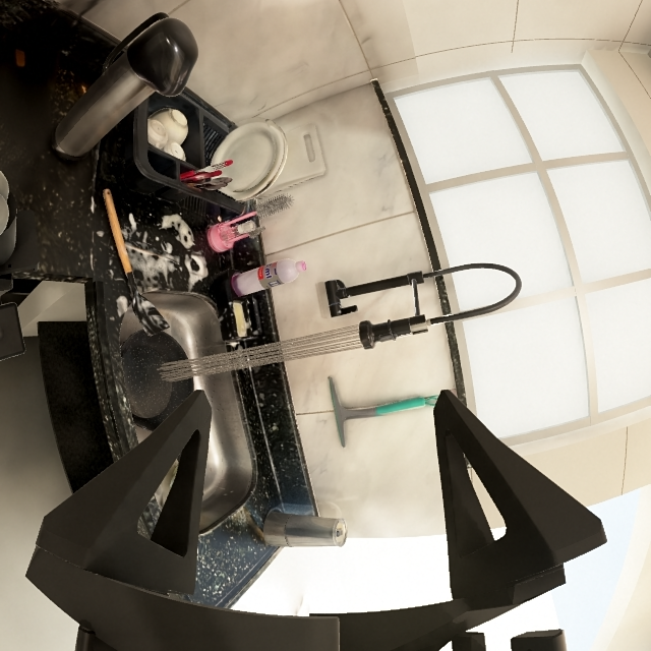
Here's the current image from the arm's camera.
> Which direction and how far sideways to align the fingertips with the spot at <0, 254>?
left 26.7cm
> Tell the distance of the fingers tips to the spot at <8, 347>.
about 24.9cm
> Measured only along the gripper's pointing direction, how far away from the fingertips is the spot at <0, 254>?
about 8.9cm
